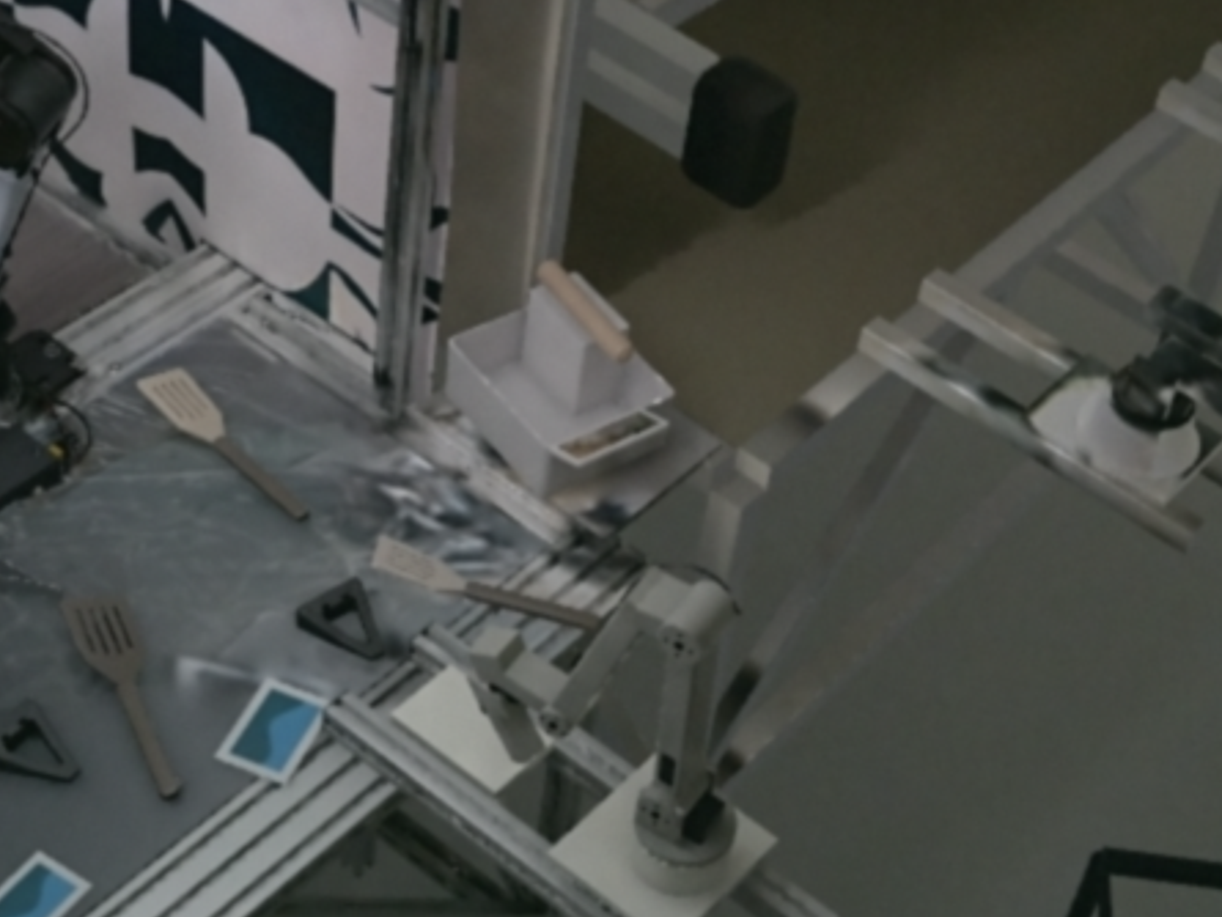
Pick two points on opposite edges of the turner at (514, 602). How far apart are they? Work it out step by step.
Actual size ≈ 20.5 cm
Edge pixels: (376, 551), (592, 631)
Size in pixels = √((592 - 376)² + (631 - 551)²) = 230 px
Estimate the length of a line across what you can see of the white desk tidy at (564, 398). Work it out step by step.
Actual size ≈ 18.9 cm
Edge pixels: (494, 321), (624, 463)
Size in pixels = √((624 - 494)² + (463 - 321)²) = 193 px
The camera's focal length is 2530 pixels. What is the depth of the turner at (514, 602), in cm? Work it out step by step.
Distance from the camera = focal length × actual size / size in pixels = 2530 × 20.5 / 230 = 225.5 cm
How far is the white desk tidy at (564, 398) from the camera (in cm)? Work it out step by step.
Distance from the camera = focal length × actual size / size in pixels = 2530 × 18.9 / 193 = 247.8 cm
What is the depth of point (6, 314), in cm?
228.1
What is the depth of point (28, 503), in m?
2.268
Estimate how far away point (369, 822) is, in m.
2.113
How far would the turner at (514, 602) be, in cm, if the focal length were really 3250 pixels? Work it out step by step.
Distance from the camera = focal length × actual size / size in pixels = 3250 × 20.5 / 230 = 289.7 cm
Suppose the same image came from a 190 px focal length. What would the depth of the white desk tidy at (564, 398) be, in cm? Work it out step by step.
Distance from the camera = focal length × actual size / size in pixels = 190 × 18.9 / 193 = 18.6 cm
